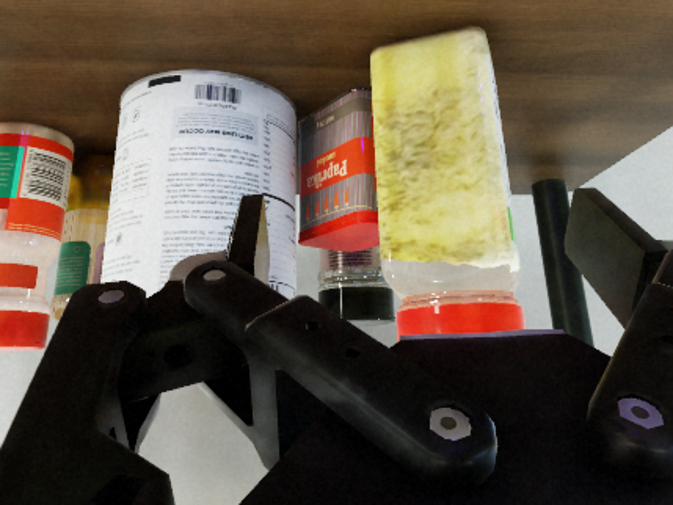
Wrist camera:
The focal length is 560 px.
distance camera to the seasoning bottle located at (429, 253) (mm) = 232
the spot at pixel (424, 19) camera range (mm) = 242
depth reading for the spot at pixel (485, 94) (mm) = 236
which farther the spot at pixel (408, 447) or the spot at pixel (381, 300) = spot at pixel (381, 300)
